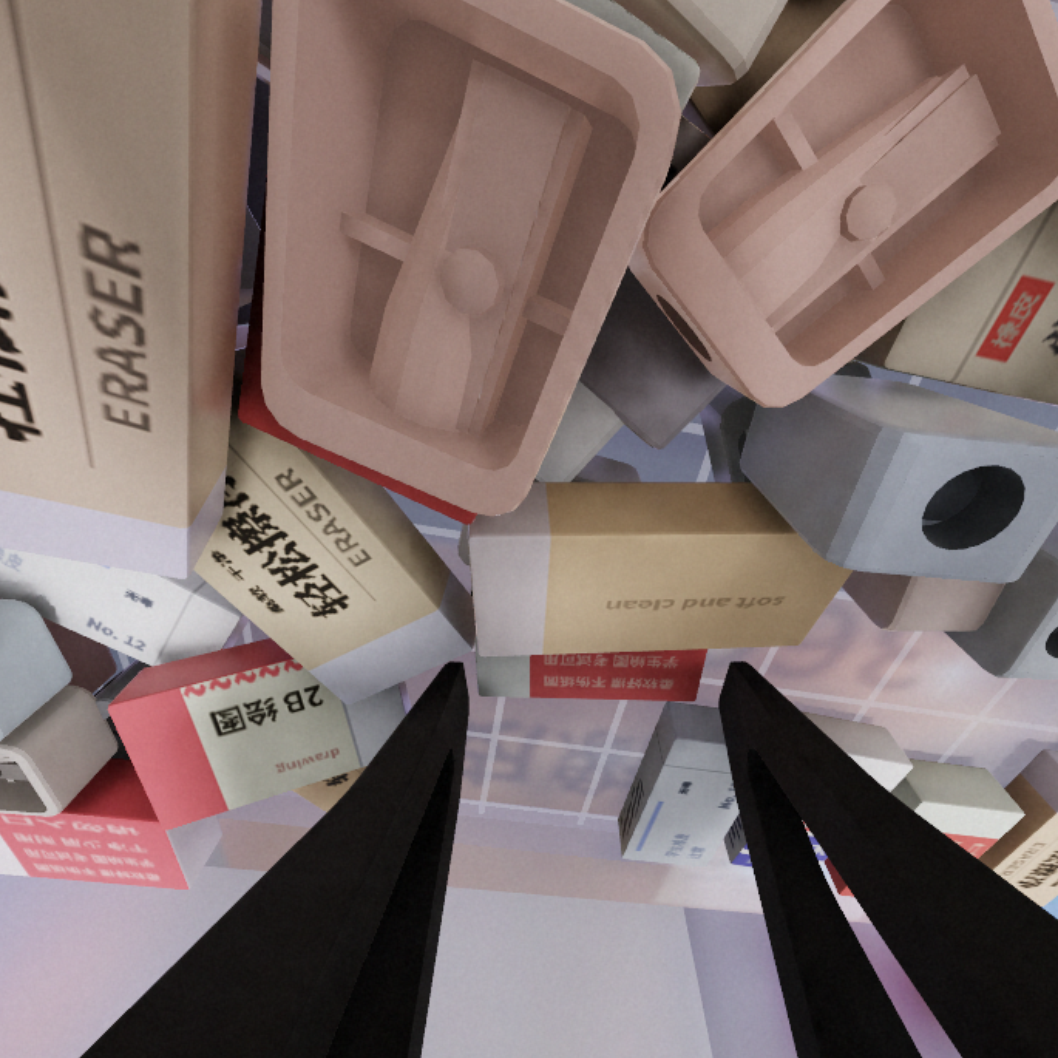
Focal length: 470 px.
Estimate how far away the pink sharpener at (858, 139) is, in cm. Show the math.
Physical size ≈ 2.1 cm
Edges: (784, 64), (977, 260)
Size in pixels = √((977 - 784)² + (260 - 64)²) = 275 px
Distance from the camera = focal length · physical size / size in pixels = 470 · 2.1 / 275 = 3.6 cm
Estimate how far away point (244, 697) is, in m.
0.08
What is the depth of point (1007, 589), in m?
0.07
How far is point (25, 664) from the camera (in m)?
0.08
